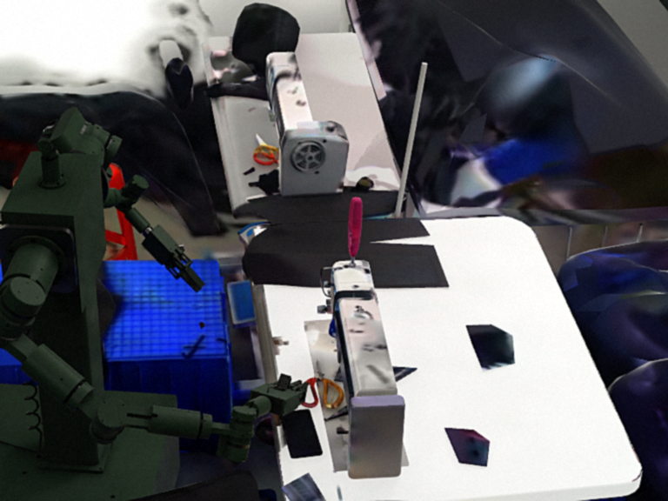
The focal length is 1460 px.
Q1. Work out how far pixel x=57, y=293 is from the grey sewing machine located at x=304, y=169. Tell me briefly.
A1. Approximately 1.04 m.

Q2. Need depth of the dark grey fabric located at x=265, y=204 from the camera. Tell me briefly.
A2. The camera is 4.36 m from the dark grey fabric located at x=265, y=204.

Q3. Farther one, the grey sewing machine located at x=304, y=169 or the white sewing machine located at x=376, y=396? Tell me briefly.
A3. The grey sewing machine.

Q4. Judging from the image, how far is the white sewing machine located at x=376, y=396 from the dark grey fabric located at x=265, y=204? Tell me briefly.
A4. It's about 1.20 m.

